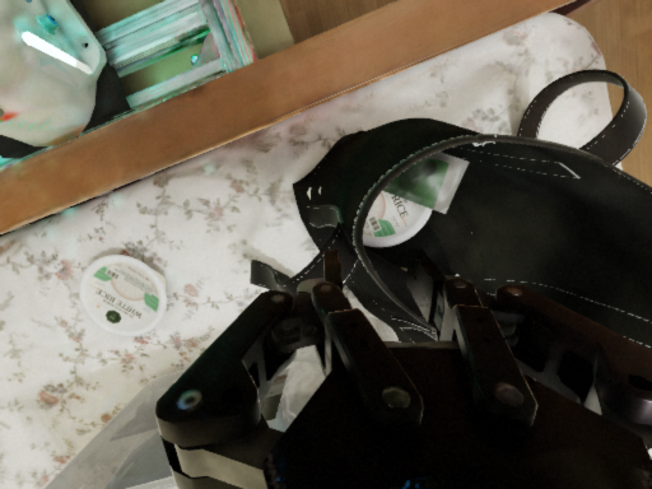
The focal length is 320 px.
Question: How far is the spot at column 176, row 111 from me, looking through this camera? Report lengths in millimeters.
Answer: around 359 millimeters

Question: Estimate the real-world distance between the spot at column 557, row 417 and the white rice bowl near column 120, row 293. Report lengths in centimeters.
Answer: around 57.6 centimeters

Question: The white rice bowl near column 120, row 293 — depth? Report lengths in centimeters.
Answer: around 50.6 centimeters

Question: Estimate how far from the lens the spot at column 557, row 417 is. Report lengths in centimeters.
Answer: around 7.4 centimeters

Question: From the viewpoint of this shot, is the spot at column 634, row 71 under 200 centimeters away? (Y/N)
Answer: Y

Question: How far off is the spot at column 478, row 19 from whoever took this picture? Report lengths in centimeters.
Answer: around 33.6 centimeters

